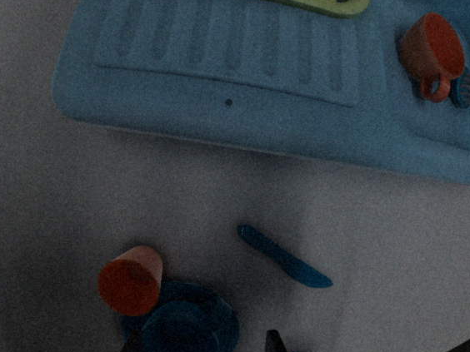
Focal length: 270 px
Operator: Is 6 inches more than the distance from the fingertips to the orange cup at (132, 285)?
A. Yes B. No
Robot: A
Operator: Of the blue cup at (176, 330) and the blue utensil at (313, 280), which do my fingertips lie closer to?
A. the blue utensil B. the blue cup
Robot: B
Operator: Break down the path from the hand to the surface at (155, 255) into its three gripper-frame parts.
A. 1.5 inches to the left, 1.8 inches up, 1.5 inches forward B. 1.5 inches to the left, 1.8 inches down, 1.5 inches forward C. 1.5 inches to the right, 1.8 inches down, 1.5 inches forward D. 1.5 inches to the right, 1.8 inches up, 1.5 inches forward
Robot: A
